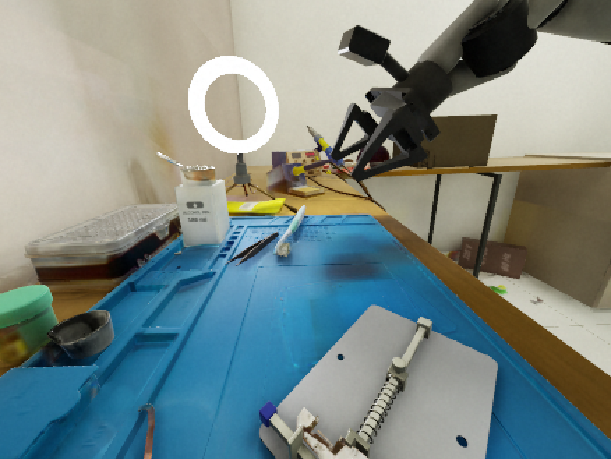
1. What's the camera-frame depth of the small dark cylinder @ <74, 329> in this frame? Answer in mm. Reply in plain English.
I'd say 164 mm.
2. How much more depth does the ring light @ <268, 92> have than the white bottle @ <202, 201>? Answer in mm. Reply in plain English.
I'd say 125 mm.
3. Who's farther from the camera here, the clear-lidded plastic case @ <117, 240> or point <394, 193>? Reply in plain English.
Looks like point <394, 193>.
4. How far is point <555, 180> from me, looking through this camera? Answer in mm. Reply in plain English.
1375 mm, roughly.
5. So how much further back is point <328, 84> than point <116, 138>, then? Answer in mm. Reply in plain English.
It's 931 mm farther away.
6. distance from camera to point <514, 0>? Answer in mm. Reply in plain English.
It's about 206 mm away.
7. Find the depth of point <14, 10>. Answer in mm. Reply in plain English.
I'd estimate 218 mm.
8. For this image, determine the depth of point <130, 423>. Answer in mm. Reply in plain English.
About 116 mm from the camera.
